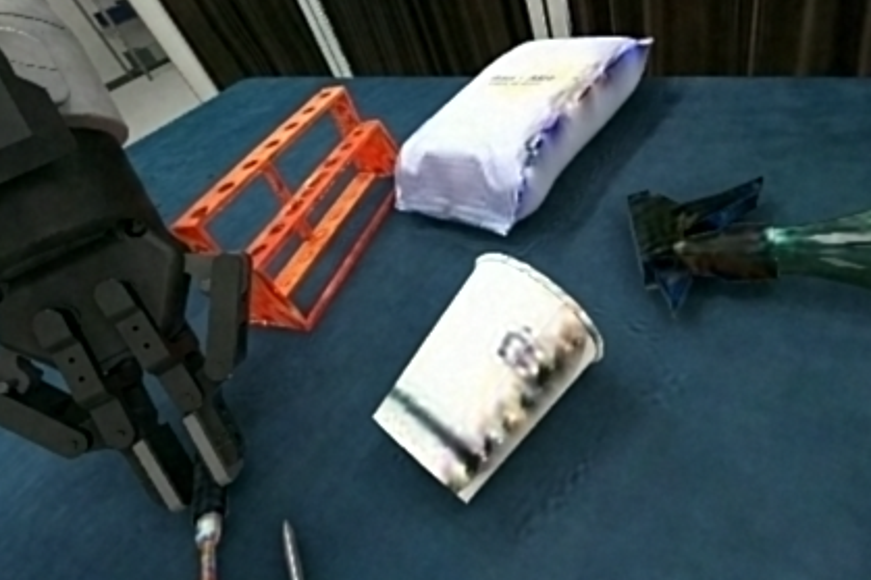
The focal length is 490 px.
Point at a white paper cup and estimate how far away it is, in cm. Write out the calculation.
Location: (499, 348)
Endpoints: (407, 450), (559, 287)
Size in the image = √((559 - 407)² + (450 - 287)²) = 223 px
True size ≈ 8.6 cm
Distance from the camera = focal length × true size / size in the image = 490 × 8.6 / 223 = 18.9 cm
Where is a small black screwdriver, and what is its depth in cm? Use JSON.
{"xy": [206, 512], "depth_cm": 22.0}
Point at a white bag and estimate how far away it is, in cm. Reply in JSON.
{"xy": [439, 175], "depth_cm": 36.0}
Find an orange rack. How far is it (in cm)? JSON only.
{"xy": [271, 296], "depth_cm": 31.2}
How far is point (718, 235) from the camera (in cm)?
24.7
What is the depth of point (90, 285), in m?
0.219
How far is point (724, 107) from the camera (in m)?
0.394
